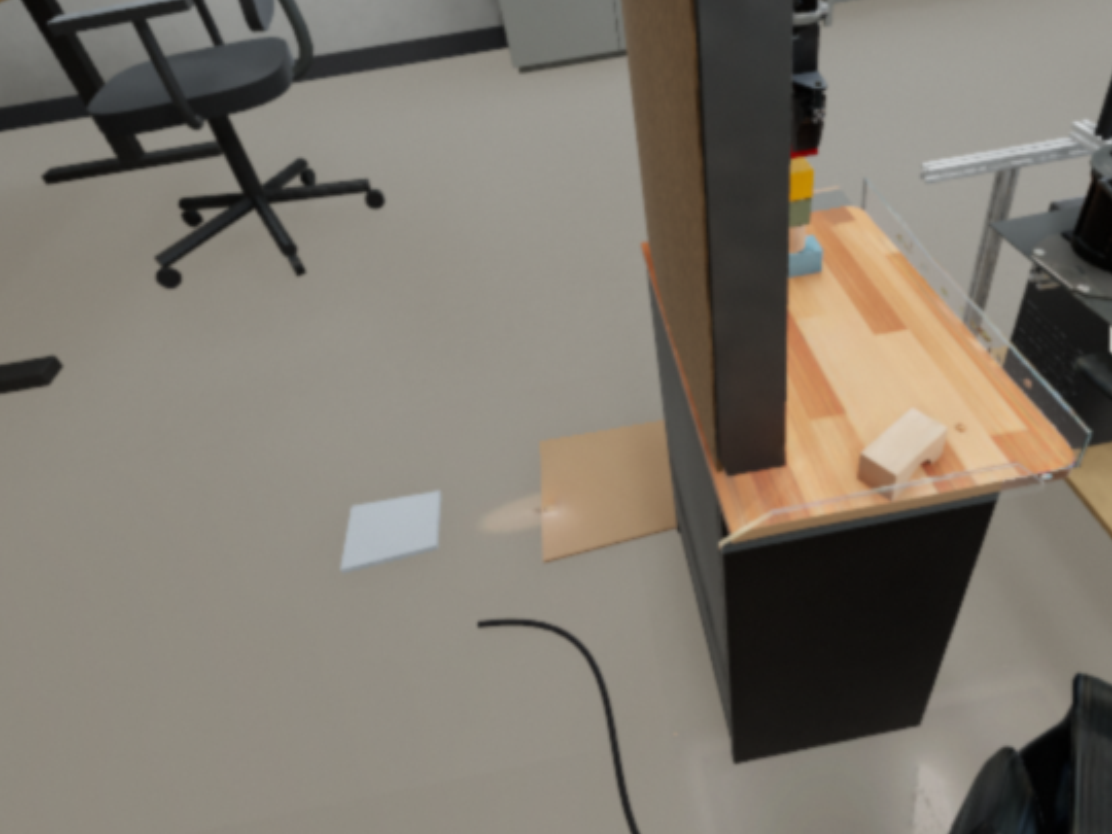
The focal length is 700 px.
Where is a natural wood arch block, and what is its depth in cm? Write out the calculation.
Location: (907, 433)
Edge pixels: (865, 484), (937, 422)
Span in pixels = sqrt((937 - 865)^2 + (484 - 422)^2) = 95 px
Actual span ≈ 6.9 cm
Distance = focal length * actual span / span in pixels = 700 * 6.9 / 95 = 50.8 cm
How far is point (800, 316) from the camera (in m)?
0.663
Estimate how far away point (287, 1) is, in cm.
177.0
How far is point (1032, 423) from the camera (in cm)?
53.2
